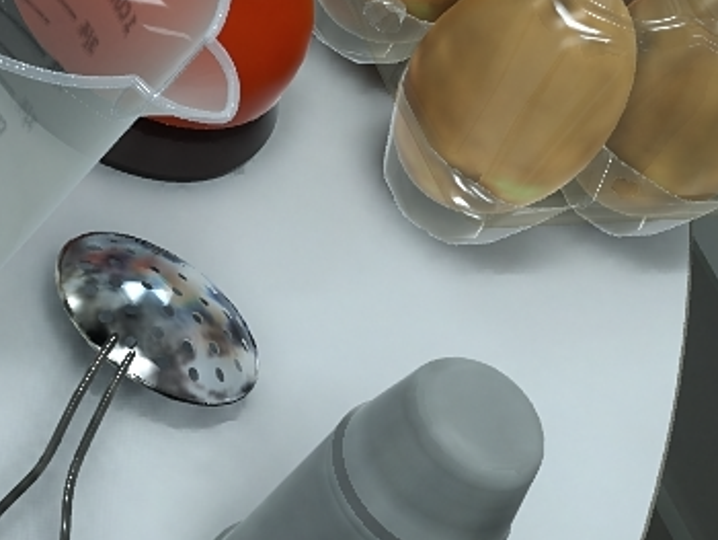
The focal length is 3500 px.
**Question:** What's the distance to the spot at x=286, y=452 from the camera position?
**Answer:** ~27.3 in

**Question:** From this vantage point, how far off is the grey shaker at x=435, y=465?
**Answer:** ~24.1 in

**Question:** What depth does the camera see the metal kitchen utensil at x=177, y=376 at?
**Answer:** ~26.6 in

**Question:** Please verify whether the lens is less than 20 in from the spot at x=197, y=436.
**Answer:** no

